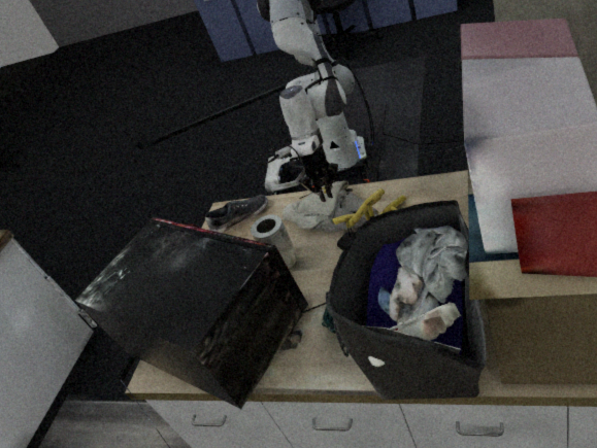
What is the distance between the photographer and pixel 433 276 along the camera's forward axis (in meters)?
1.112

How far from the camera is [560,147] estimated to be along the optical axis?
0.823 metres

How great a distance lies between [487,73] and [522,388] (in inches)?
26.74

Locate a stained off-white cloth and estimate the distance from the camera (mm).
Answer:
(409,294), 1141 mm

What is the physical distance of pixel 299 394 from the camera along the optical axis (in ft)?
4.374

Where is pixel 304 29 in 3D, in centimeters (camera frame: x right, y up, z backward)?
(1.9, 58.4, -160.6)

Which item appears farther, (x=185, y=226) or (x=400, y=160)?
(x=400, y=160)

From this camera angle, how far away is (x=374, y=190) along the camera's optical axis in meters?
1.834

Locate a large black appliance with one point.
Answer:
[186, 319]

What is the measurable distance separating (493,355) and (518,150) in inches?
23.25

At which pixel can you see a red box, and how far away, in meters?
(546,225), 0.861 meters

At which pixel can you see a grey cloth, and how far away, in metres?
[436, 255], 1.137 metres

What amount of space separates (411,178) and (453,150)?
1591 mm

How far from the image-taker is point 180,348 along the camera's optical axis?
121.0 cm

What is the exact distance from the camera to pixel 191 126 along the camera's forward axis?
218.5cm

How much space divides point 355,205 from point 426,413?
71.9 cm

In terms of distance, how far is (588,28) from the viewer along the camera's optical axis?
1.113 metres

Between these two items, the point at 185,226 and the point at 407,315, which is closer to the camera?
the point at 407,315

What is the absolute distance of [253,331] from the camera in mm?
1326

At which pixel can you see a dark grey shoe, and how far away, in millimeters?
[249, 206], 1921 millimeters

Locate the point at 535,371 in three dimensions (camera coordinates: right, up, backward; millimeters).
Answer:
(502, -312, -1116)

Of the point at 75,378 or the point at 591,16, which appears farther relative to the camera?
the point at 75,378
